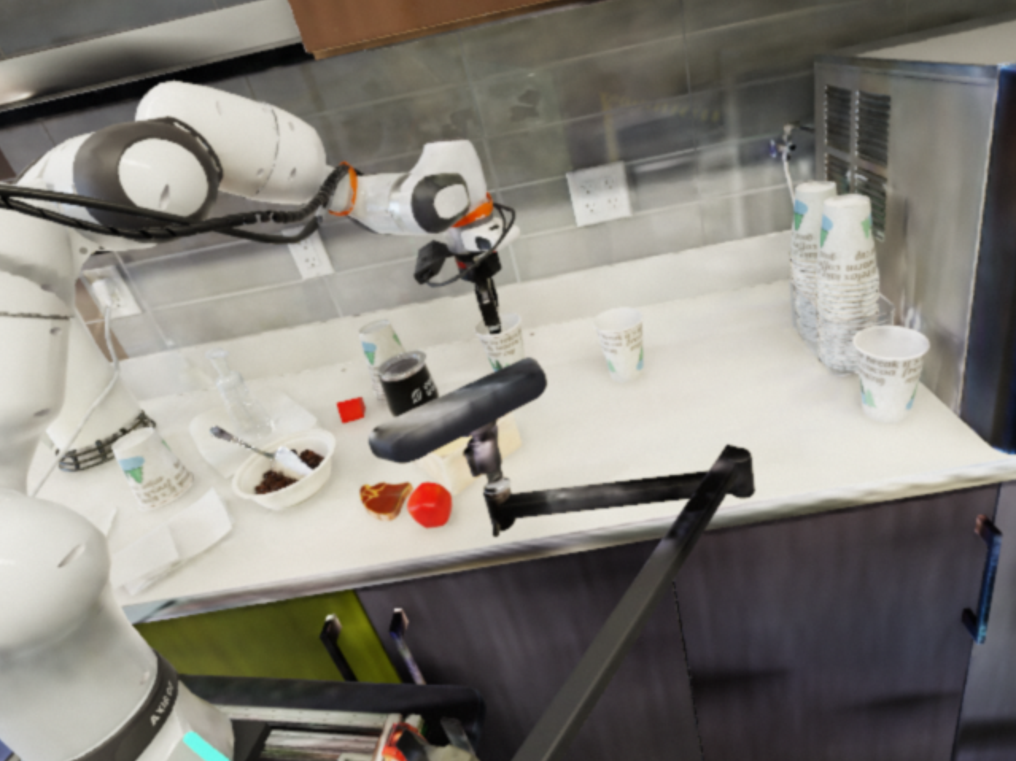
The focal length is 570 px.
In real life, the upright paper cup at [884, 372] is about 134 mm long.
